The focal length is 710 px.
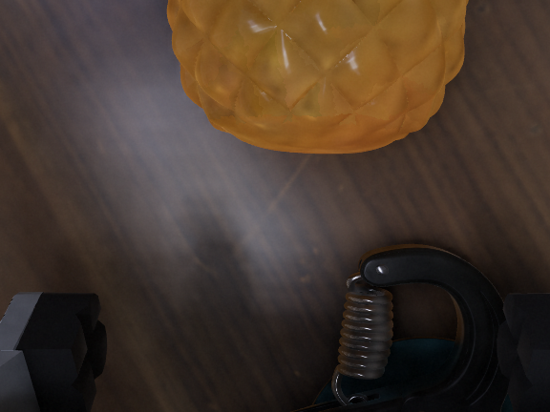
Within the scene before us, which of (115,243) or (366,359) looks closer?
(366,359)

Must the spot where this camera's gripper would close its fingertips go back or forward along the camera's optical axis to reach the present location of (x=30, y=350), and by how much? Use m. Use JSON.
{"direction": "back", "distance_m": 0.019}

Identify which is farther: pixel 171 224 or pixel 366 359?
pixel 171 224

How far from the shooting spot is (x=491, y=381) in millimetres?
227

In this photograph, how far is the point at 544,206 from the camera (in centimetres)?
24.5

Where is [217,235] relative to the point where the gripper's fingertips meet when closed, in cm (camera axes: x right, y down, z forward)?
(-2.6, -1.1, 10.9)

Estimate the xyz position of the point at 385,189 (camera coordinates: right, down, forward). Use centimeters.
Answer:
(3.8, -0.6, 24.7)

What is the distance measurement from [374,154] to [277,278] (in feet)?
0.180

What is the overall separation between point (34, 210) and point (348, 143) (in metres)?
0.124

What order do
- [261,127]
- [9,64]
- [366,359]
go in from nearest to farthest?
[261,127], [366,359], [9,64]

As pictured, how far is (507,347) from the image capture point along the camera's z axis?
135mm

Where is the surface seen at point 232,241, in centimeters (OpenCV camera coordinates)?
(-1.5, 1.3, 25.1)

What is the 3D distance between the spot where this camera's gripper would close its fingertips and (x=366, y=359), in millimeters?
96

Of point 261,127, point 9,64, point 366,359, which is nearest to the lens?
point 261,127

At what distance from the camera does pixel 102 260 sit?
25.3 cm

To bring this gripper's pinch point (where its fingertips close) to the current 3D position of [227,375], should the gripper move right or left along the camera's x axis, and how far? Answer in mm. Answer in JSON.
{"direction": "left", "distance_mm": 22}

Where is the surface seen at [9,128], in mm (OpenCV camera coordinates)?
(-92, -27, 252)

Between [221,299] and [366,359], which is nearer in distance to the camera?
[366,359]

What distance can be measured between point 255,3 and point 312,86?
2.3cm

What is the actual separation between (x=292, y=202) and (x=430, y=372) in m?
0.076

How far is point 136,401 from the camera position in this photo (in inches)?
10.05

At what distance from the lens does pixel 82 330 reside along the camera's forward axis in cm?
12.8

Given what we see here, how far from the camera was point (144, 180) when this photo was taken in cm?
25.1

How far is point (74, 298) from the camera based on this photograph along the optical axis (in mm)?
133

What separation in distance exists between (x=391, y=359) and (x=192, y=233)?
82 mm

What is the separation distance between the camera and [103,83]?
0.249 metres

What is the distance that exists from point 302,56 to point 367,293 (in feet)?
0.358
